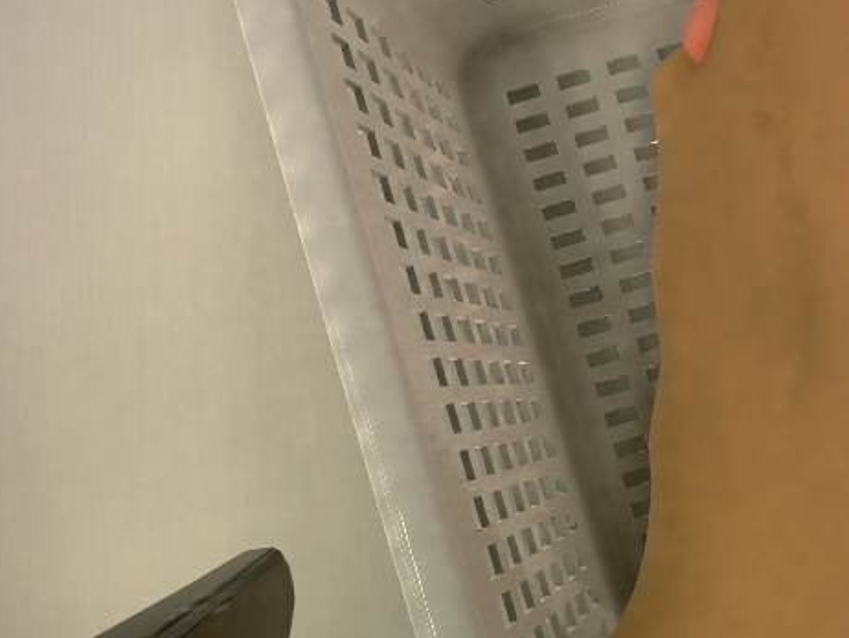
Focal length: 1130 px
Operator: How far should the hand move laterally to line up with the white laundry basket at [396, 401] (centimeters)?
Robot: For the white laundry basket at [396, 401]: 4 centimeters left.
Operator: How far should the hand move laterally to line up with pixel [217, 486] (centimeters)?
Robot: For pixel [217, 486]: 11 centimeters left.
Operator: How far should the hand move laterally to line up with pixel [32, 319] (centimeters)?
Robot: For pixel [32, 319]: 16 centimeters left.
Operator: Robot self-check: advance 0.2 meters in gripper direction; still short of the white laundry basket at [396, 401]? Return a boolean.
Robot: False
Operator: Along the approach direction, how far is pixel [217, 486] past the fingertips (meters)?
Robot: Roughly 0.12 meters.
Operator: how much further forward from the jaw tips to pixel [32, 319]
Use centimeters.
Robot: About 15 centimeters along the axis.
